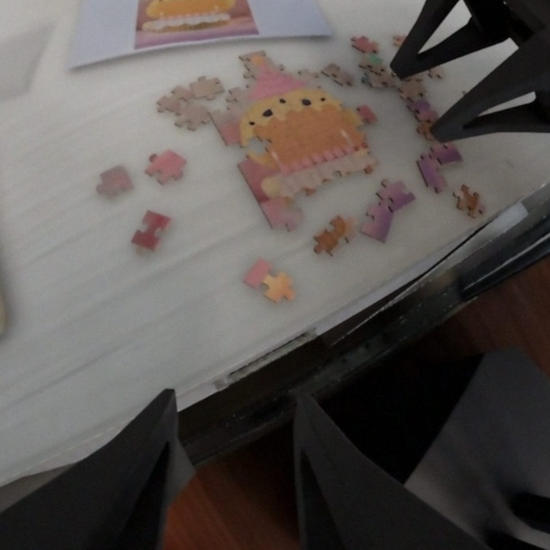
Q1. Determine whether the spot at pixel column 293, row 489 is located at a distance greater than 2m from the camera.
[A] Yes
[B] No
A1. B

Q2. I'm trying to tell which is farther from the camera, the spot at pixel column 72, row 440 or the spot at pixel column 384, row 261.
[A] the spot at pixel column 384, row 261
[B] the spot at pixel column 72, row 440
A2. A

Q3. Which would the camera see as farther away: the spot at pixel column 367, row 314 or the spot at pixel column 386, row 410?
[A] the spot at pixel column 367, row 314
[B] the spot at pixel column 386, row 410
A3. B

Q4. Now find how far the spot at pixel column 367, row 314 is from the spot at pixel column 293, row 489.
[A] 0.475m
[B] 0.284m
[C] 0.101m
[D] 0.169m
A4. A

